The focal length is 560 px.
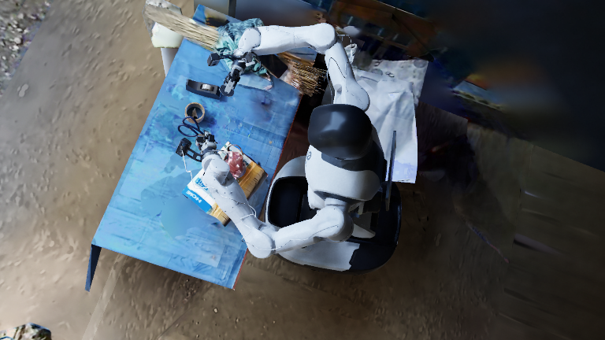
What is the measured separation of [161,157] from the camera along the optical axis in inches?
96.18

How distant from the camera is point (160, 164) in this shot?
2.44m

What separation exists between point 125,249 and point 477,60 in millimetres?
2009

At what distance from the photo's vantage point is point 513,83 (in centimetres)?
307.9

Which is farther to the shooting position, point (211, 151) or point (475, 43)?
point (475, 43)

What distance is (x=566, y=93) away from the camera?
118.30 inches

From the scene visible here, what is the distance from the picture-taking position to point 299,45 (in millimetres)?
2245

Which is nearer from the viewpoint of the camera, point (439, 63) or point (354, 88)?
point (354, 88)

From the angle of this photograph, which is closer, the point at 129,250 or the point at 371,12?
the point at 129,250

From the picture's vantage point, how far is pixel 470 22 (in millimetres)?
2705

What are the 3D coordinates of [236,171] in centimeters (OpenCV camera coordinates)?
(-27.1, 0.8, 231.7)

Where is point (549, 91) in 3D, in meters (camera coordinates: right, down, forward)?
(1.339, -0.425, 3.044)

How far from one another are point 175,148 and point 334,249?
1.00 m

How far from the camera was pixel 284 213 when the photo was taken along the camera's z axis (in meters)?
3.07

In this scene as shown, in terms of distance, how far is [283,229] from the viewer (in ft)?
6.87

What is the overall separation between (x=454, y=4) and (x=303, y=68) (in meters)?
0.77

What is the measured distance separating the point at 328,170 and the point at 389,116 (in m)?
1.01
